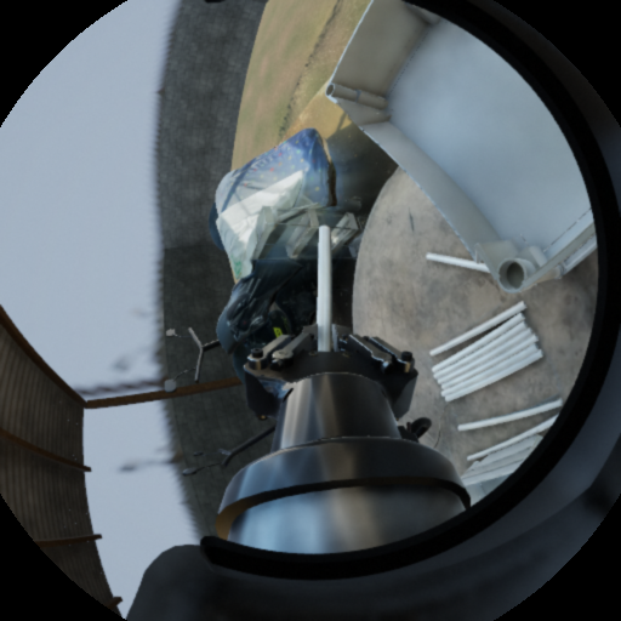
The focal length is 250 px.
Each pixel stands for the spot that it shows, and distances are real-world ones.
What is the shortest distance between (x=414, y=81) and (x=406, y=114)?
43 mm

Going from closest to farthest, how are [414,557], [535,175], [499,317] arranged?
[414,557] < [535,175] < [499,317]

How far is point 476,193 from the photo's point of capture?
0.157 meters

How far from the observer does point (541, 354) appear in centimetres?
27.5

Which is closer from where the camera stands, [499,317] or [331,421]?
[331,421]

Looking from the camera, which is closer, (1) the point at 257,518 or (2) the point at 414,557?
(2) the point at 414,557

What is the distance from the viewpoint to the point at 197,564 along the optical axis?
0.009m

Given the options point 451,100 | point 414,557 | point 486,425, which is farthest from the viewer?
point 486,425

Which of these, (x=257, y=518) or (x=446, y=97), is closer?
(x=257, y=518)

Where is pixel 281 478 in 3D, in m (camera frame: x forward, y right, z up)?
(0.039, -0.005, -0.032)

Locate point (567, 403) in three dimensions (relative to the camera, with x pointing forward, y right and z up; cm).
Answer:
(0.8, 1.5, -0.6)

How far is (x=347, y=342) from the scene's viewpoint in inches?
6.36

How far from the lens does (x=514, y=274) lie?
0.105 metres

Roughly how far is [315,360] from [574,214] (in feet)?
0.661

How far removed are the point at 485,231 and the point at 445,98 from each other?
0.137 metres

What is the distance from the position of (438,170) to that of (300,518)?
0.248m

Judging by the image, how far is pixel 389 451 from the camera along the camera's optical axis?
4.2cm

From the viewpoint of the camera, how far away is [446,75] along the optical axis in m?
0.133

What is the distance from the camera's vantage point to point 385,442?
45 mm

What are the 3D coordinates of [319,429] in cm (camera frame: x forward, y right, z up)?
(6.4, 0.3, -3.3)

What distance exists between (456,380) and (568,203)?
0.431 meters

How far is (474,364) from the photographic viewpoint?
1.309 feet
